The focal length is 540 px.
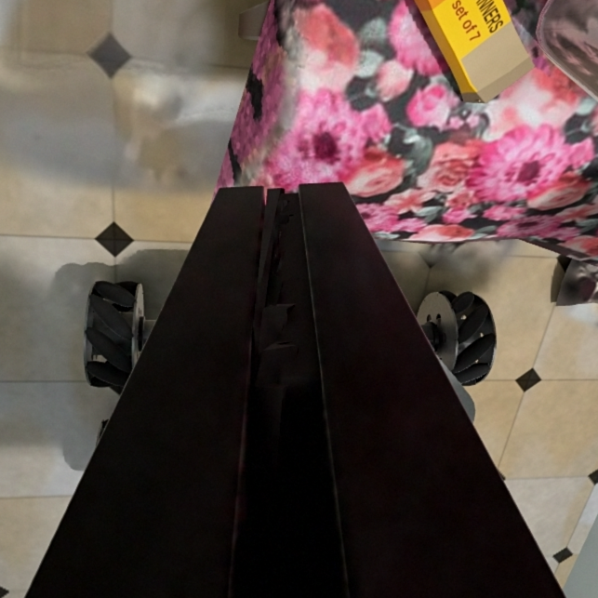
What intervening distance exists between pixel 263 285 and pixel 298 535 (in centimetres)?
2.0

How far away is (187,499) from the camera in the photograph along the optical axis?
2.6 cm

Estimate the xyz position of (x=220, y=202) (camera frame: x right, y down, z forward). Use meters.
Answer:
(-0.010, -0.013, 0.069)

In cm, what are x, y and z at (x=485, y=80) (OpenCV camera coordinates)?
(11.0, -12.9, 31.8)

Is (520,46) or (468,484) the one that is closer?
(468,484)

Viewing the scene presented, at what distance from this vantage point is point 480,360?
3.343ft

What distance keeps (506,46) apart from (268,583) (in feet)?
1.130

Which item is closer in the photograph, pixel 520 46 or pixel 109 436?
pixel 109 436

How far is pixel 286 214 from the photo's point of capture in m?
0.067

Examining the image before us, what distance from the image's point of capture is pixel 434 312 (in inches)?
41.06

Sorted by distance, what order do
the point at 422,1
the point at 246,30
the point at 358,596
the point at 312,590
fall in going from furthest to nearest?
the point at 246,30 → the point at 422,1 → the point at 312,590 → the point at 358,596

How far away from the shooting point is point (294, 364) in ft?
0.123

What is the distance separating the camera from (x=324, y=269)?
4.9 centimetres

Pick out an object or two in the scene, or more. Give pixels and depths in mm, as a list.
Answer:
- cardboard box (485, 45): 309 mm

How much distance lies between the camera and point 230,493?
0.026 m

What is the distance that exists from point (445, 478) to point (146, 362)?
0.068 feet

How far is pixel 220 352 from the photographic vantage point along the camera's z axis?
0.123 feet
